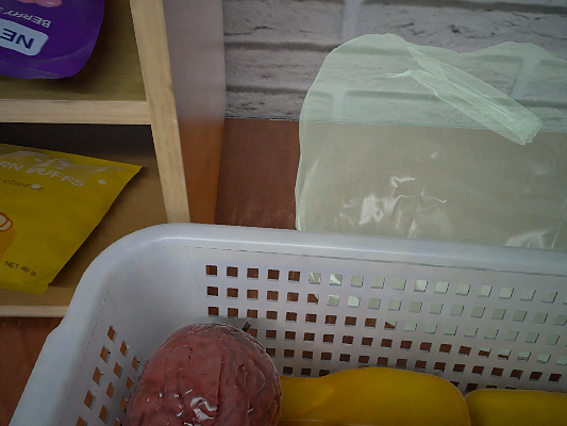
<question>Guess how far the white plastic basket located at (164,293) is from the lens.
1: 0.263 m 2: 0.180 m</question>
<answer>1</answer>
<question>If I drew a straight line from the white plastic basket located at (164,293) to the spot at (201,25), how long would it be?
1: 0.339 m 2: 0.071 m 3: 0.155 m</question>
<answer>3</answer>
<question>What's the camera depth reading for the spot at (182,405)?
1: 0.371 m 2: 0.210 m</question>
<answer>2</answer>
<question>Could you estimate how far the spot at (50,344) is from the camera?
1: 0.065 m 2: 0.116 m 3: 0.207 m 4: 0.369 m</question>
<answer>3</answer>
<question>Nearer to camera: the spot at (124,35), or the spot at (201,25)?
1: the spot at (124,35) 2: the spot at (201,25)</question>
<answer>1</answer>
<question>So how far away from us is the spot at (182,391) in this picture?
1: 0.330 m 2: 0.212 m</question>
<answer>2</answer>
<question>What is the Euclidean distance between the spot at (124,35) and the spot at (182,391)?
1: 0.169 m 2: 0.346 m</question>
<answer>1</answer>
